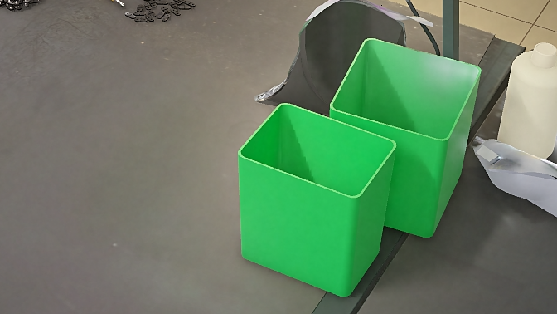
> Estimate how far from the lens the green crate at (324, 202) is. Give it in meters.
2.01
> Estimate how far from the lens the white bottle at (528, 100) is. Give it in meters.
2.32
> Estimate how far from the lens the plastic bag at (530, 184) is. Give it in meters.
2.23
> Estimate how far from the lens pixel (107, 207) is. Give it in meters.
2.24
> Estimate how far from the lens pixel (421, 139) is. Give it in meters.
2.10
